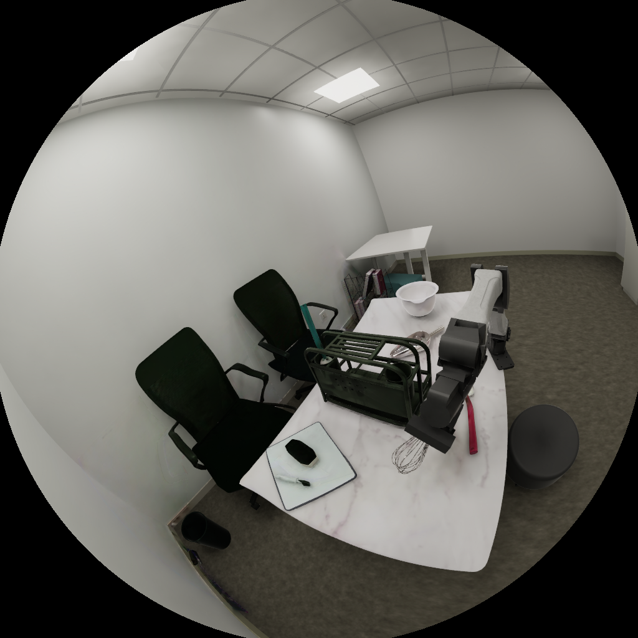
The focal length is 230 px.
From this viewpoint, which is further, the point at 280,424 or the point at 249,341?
the point at 249,341

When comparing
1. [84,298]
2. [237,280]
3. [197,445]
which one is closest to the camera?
[84,298]

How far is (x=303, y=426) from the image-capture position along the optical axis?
72.4 cm

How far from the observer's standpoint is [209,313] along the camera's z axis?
1.342 meters

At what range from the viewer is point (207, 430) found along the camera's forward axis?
3.752 ft

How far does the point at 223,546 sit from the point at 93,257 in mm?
1807

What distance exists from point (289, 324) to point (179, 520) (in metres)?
1.804

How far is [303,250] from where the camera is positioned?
2042mm

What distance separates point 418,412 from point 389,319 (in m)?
0.617

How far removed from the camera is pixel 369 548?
307mm

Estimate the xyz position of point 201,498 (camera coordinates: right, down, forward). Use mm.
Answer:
(-871, 1333, 1133)

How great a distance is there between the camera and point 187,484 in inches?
42.73

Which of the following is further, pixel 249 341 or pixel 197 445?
pixel 249 341

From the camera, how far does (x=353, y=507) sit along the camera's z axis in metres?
0.419

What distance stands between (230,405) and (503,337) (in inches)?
57.54

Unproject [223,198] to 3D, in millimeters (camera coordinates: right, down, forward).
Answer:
(-688, -873, 1372)

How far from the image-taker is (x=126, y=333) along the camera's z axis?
0.920 m
